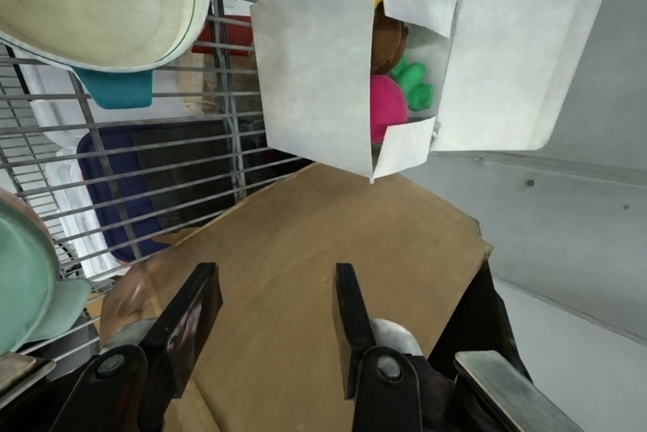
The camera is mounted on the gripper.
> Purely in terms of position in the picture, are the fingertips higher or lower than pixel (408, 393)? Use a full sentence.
The fingertips are higher in the picture.
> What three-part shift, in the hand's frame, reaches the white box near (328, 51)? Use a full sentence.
The arm brings its fingertips to the white box near (328, 51) by translating the gripper 2.8 cm right, 11.0 cm up and 11.2 cm forward.
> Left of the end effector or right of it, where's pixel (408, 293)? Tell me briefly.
To grasp pixel (408, 293), the jaws have to slide right.
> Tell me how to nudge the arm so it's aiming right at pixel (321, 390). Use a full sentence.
Before approaching pixel (321, 390), the arm must first move 2.1 cm right and 8.4 cm down.
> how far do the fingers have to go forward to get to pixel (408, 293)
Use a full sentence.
Along the tool axis, pixel (408, 293) sits beyond the tool tip by 7.7 cm.
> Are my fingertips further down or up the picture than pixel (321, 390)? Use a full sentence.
In the picture, the fingertips appear further up.
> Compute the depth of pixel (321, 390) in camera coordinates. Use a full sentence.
The estimated depth of pixel (321, 390) from the camera is 13.8 cm.
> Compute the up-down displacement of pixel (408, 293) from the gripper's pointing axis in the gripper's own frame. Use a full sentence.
In the gripper's own frame, pixel (408, 293)'s up/down displacement from the approach line is 7.4 cm down.
